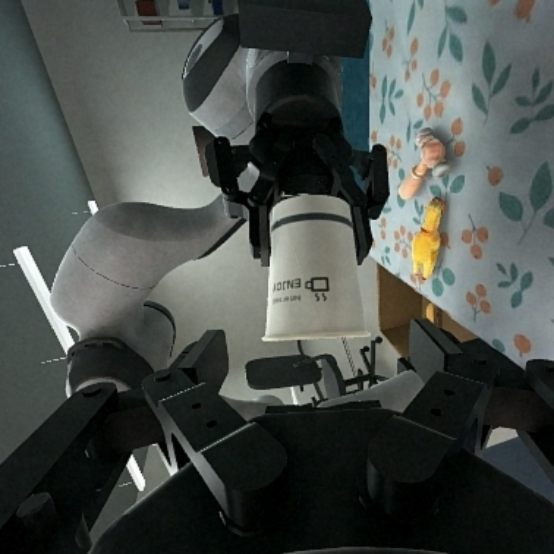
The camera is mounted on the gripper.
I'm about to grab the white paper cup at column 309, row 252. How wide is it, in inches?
The white paper cup at column 309, row 252: about 2.1 inches.

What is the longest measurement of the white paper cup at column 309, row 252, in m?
Estimated 0.086 meters.

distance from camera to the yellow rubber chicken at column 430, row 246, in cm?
About 51.6 centimeters from the camera.

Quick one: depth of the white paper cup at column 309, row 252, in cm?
Maybe 18.0 centimeters.

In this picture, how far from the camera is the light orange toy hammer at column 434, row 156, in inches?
I'd estimate 18.2 inches.

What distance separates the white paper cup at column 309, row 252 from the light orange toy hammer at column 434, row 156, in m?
~0.379 meters

